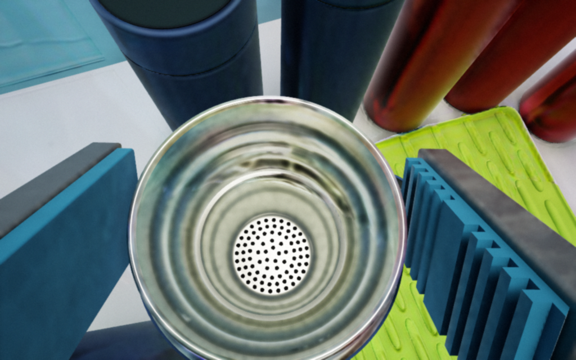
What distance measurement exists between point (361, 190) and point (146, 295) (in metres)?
0.049

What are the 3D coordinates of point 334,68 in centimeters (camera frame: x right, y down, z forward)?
(2.6, -6.2, 21.4)

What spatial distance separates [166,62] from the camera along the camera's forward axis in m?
0.151

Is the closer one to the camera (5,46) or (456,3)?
(456,3)

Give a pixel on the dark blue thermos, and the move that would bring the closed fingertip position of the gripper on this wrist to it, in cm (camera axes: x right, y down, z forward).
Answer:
(279,265), offset (0.1, 2.3, 3.6)

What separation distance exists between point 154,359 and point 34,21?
0.951 ft

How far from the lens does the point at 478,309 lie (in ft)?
0.163

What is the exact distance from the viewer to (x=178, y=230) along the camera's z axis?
88mm

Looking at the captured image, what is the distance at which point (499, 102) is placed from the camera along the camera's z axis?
35.4 cm

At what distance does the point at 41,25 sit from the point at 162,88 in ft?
0.768

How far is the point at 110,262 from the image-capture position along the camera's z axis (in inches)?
2.74

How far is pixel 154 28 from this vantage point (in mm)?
136

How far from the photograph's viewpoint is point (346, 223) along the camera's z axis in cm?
9.5

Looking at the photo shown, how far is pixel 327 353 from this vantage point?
6.5 cm

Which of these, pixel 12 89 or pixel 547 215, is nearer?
pixel 547 215

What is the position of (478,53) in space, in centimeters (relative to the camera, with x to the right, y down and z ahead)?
(12.6, -8.3, 25.6)
